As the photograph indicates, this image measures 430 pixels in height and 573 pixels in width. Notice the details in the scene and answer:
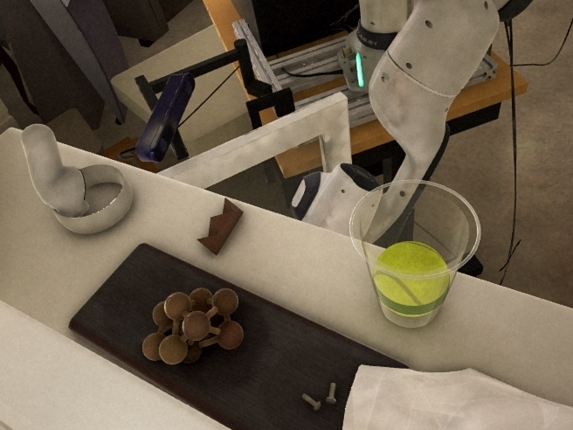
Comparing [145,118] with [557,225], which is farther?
[145,118]

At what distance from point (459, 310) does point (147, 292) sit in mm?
301

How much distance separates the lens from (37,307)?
52.8 cm

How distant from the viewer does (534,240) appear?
190.9 centimetres

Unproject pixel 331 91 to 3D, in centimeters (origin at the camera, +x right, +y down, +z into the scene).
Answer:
(10.5, -28.8, 118.5)

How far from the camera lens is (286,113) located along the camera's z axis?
3.771 ft

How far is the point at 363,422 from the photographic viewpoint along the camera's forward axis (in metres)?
0.357

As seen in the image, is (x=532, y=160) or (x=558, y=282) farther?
(x=532, y=160)

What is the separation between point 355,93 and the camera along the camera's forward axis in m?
1.172

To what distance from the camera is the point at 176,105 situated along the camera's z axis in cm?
76.6

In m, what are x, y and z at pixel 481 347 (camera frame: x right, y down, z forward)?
(0.165, 0.112, 0.436)

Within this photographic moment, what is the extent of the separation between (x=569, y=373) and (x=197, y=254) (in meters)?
0.355

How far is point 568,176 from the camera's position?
6.833ft

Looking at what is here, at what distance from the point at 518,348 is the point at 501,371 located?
2.6 centimetres

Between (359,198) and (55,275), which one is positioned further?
(359,198)

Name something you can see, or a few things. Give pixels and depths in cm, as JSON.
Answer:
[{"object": "white hand controller", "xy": [44, 159], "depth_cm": 53.8}, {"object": "clear plastic cup", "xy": [401, 220], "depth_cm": 44.3}, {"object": "brown wooden ball ornament", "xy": [192, 341], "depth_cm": 44.1}]

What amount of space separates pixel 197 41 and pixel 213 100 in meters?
0.491

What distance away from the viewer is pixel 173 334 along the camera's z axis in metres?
0.433
